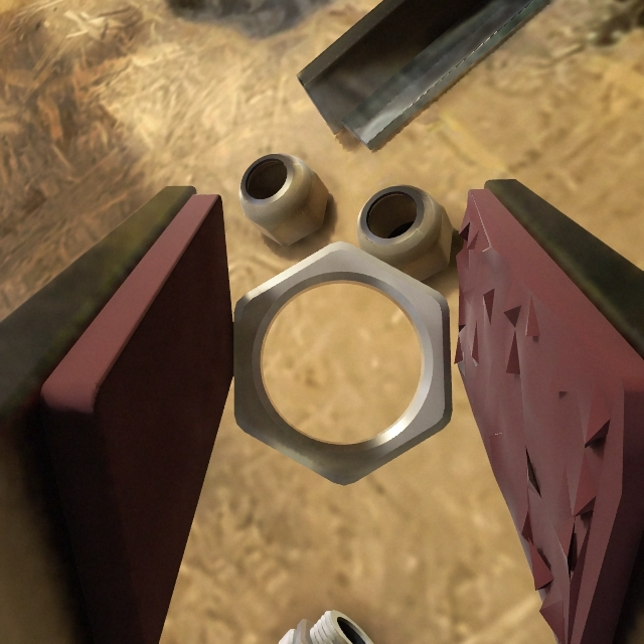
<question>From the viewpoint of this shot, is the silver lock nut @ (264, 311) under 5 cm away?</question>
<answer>No.</answer>
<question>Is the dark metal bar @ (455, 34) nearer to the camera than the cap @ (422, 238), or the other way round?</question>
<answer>cap</answer>
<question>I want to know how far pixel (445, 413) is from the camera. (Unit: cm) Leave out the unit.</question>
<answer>7.7</answer>
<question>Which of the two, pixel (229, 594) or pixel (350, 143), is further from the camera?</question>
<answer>pixel (350, 143)</answer>
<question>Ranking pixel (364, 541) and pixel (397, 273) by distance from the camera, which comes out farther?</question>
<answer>pixel (364, 541)</answer>
